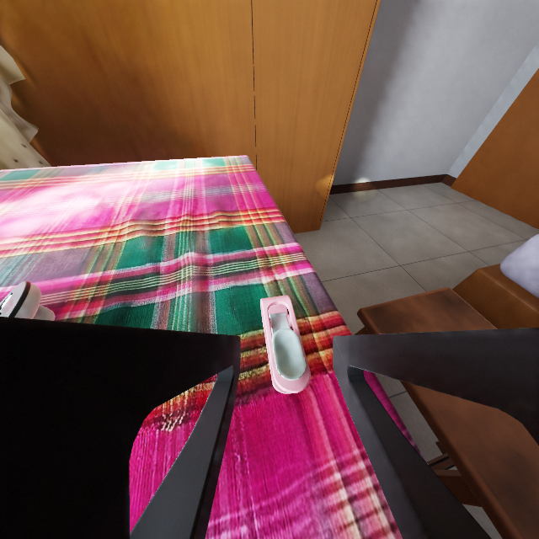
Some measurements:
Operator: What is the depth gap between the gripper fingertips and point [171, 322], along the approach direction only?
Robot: Only counting the approach direction, point [171, 322] is forward of the fingertip plane by 4.0 centimetres.
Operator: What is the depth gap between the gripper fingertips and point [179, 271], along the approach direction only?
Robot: Only counting the approach direction, point [179, 271] is forward of the fingertip plane by 7.0 centimetres.
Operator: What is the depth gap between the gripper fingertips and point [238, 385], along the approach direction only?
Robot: Only counting the approach direction, point [238, 385] is forward of the fingertip plane by 1.7 centimetres.
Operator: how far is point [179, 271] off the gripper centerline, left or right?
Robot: The left/right displacement of point [179, 271] relative to the tool tip is 8.1 centimetres to the left.
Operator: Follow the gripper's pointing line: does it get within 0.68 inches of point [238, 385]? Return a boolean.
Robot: False
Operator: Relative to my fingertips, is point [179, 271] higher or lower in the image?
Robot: Point [179, 271] is higher in the image.
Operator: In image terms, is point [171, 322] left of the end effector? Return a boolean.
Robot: True
